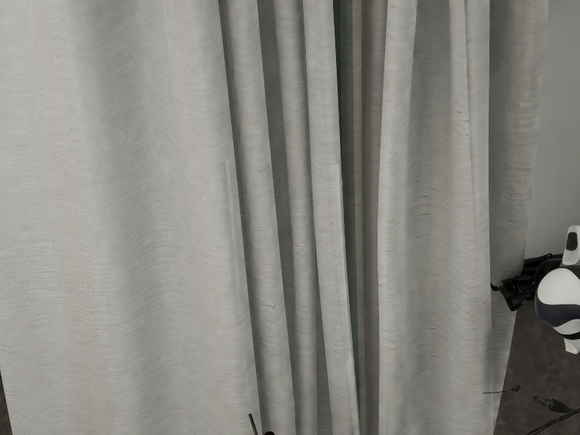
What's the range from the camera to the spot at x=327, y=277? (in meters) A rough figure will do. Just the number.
3.0
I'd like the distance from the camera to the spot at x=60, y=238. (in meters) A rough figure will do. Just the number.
2.9
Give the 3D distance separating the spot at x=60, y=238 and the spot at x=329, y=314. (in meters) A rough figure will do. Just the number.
0.4
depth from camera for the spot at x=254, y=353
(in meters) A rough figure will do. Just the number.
3.2
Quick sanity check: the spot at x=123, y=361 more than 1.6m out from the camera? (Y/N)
Y
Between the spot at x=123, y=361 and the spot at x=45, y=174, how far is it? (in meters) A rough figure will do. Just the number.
0.4
